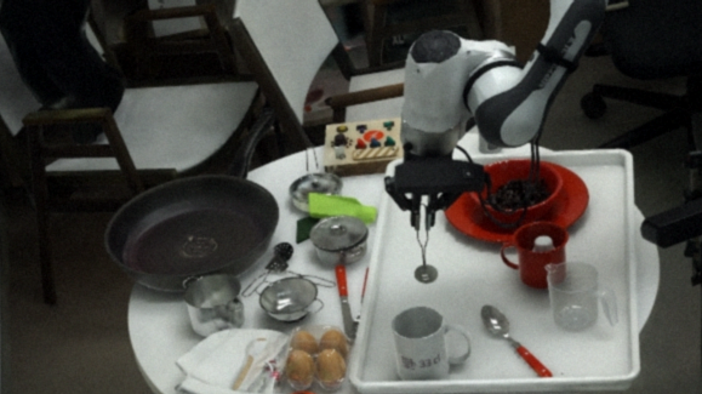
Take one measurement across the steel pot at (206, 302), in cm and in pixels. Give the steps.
Real span ≈ 9.0 cm
Opposite edges: (188, 308), (242, 300)
Span in the image = √((242 - 188)² + (308 - 300)²) = 55 px
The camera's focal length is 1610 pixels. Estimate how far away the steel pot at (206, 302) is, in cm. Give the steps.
Distance from the camera = focal length · real span / span in the image = 1610 · 9.0 / 55 = 263.5 cm
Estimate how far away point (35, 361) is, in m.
3.862
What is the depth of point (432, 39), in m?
2.302
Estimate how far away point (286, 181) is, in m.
3.037
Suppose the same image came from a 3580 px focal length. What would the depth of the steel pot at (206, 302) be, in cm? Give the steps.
Distance from the camera = focal length · real span / span in the image = 3580 · 9.0 / 55 = 585.8 cm
